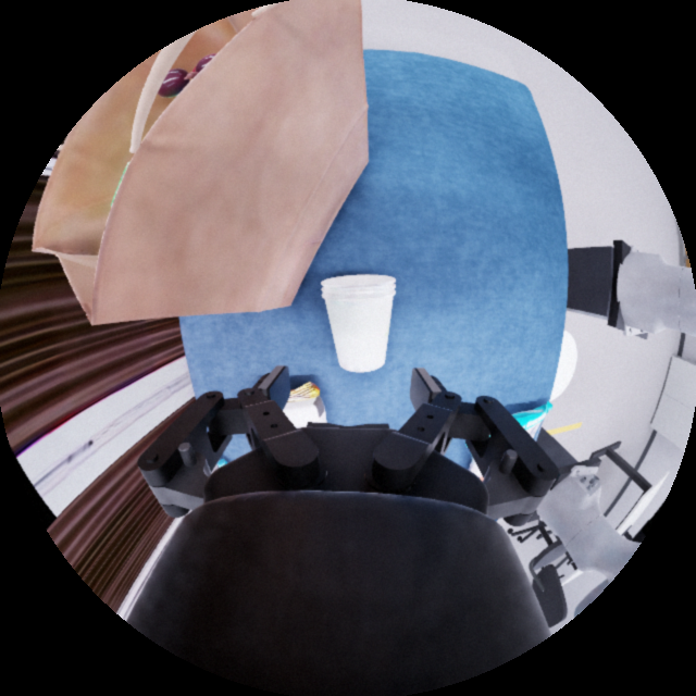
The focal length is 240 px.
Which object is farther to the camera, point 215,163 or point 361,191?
point 361,191

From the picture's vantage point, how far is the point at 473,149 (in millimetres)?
222

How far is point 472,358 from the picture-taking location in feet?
0.98

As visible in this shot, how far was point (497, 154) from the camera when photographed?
8.67 inches

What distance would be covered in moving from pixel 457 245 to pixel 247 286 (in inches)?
9.76

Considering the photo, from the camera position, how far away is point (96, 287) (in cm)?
4.9

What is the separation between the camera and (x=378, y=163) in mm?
239

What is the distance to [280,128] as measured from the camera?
8.3 centimetres

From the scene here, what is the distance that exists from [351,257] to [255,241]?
16.0 centimetres

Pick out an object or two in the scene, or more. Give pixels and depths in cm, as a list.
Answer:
- white paper cup [367, 349]: 24.0 cm

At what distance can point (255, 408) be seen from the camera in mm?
84

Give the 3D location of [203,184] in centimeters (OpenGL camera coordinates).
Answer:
(-6.0, 6.8, -7.2)

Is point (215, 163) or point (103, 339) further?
point (103, 339)

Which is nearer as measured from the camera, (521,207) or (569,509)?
(521,207)

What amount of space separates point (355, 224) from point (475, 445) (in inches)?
10.19

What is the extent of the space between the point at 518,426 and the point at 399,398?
24.4 centimetres

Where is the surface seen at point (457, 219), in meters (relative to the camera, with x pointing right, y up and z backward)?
(0.137, 0.161, -0.253)

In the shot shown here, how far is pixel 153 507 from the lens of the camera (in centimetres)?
35.9
